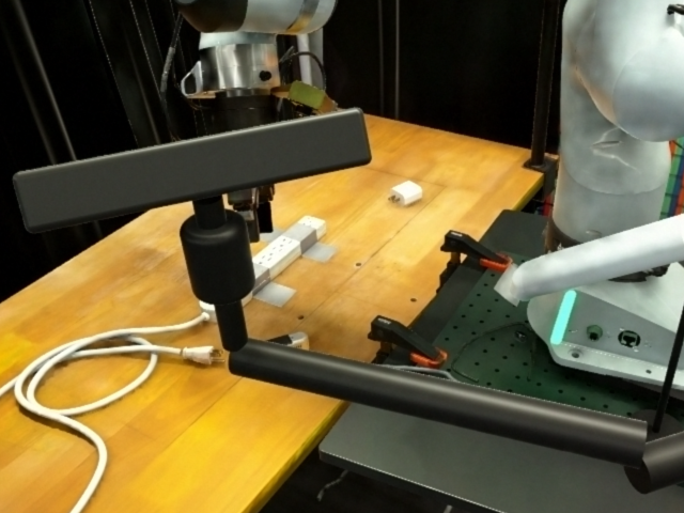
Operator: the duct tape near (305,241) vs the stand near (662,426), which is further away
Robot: The duct tape
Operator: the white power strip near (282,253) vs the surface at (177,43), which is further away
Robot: The surface at (177,43)
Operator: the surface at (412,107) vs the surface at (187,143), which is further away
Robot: The surface at (412,107)
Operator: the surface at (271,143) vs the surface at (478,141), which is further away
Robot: The surface at (478,141)
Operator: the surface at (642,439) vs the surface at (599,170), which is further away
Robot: The surface at (599,170)
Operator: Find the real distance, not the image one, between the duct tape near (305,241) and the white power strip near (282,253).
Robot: Around 2.2 inches
